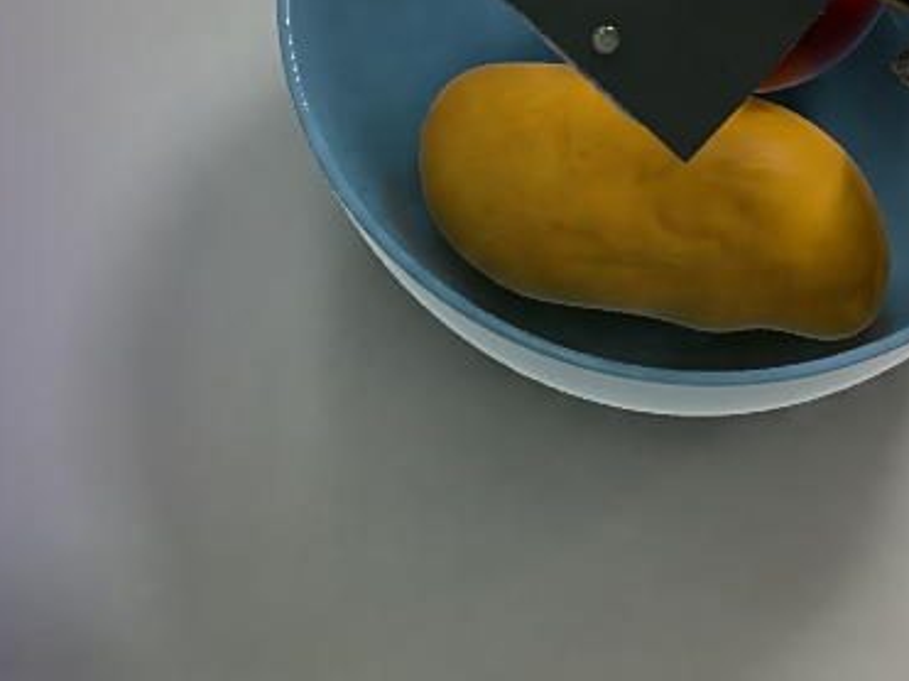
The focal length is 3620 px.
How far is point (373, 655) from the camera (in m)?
0.881
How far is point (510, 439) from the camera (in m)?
0.906
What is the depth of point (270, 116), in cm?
93.8
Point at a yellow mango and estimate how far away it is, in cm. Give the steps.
Position in the image: (542, 211)
Opposite edges: (419, 160), (889, 241)
Size in the image = sqrt((889 - 419)^2 + (241 - 160)^2) = 477 px
Physical size: about 11.6 cm
Depth = focal length * physical size / size in the image = 3620 * 11.6 / 477 = 88.0 cm
